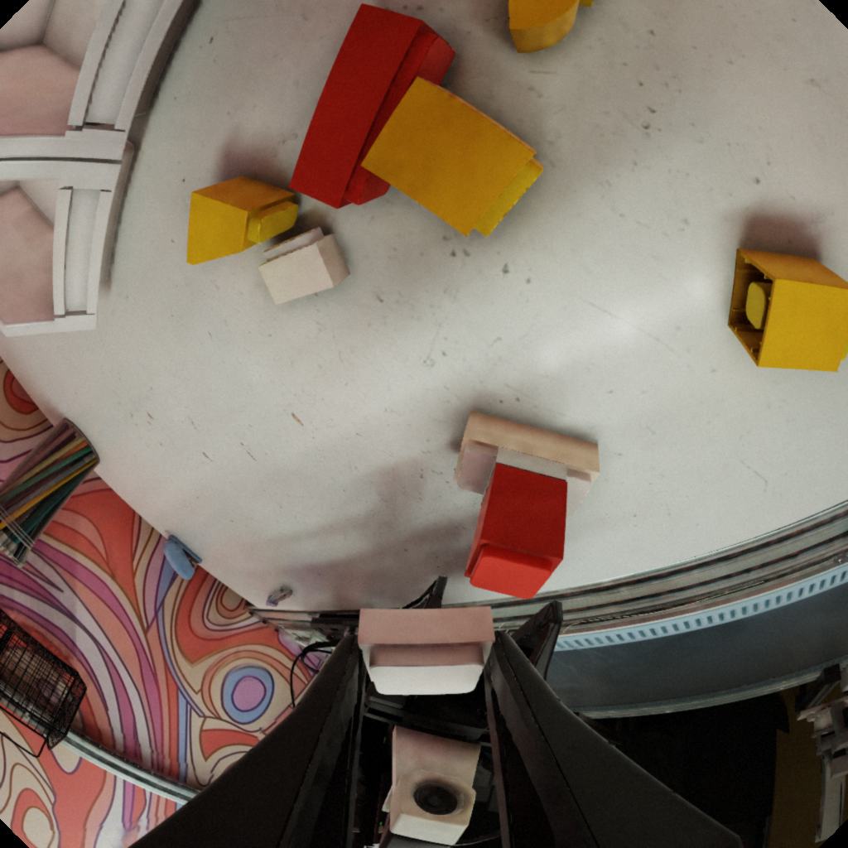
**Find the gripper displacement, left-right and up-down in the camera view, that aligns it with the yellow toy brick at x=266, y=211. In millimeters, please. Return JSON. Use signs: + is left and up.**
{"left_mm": 57, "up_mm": 115}

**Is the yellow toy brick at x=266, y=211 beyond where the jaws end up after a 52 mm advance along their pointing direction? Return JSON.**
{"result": true}

